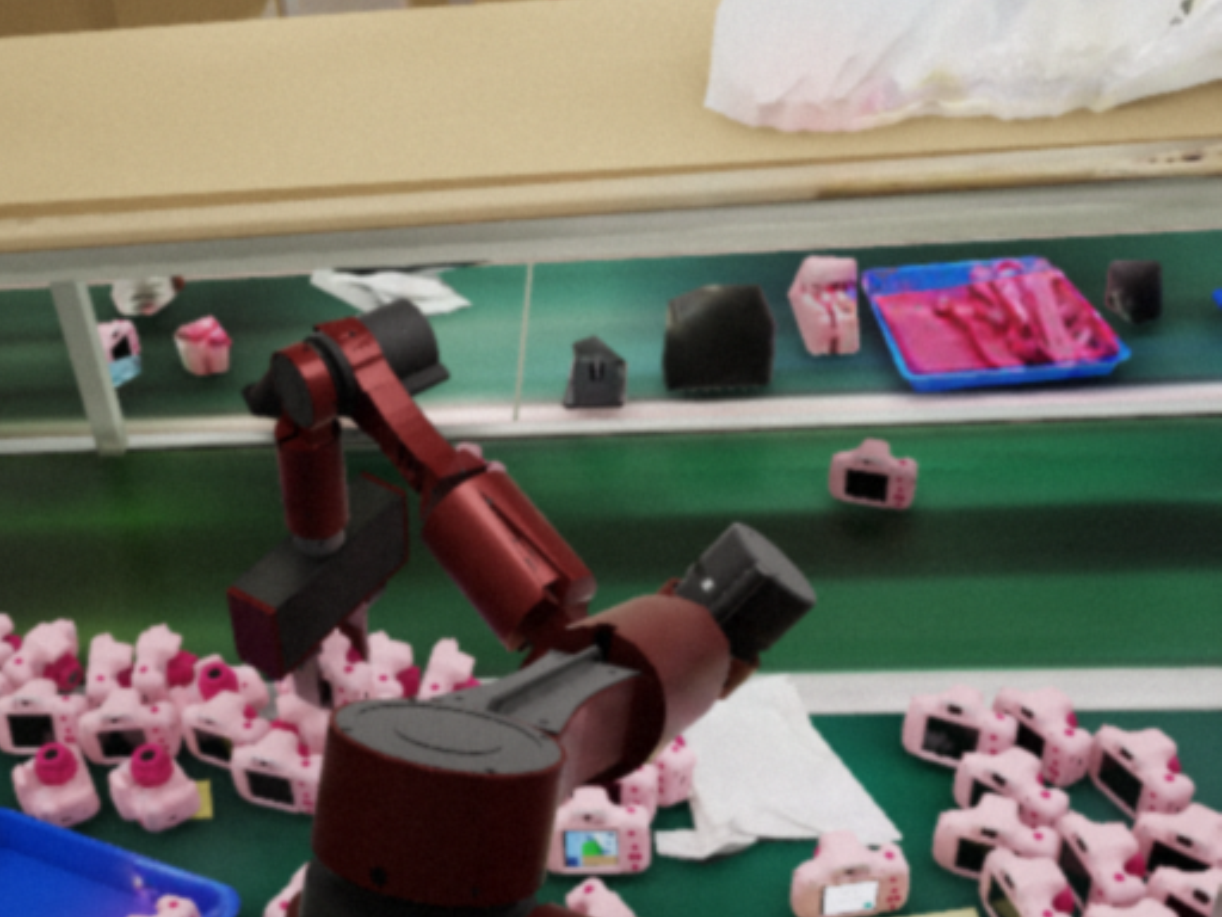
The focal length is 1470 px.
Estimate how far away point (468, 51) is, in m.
1.302
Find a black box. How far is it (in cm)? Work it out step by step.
Pixel: (736, 335)
Endpoints: (663, 337), (775, 337)
Span in the image = 775 − 663 = 112 px
Physical span ≈ 12.5 cm
Distance = focal length × physical span / span in the image = 1470 × 12.5 / 112 = 164.1 cm
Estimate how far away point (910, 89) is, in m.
1.063
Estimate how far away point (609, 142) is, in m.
1.107
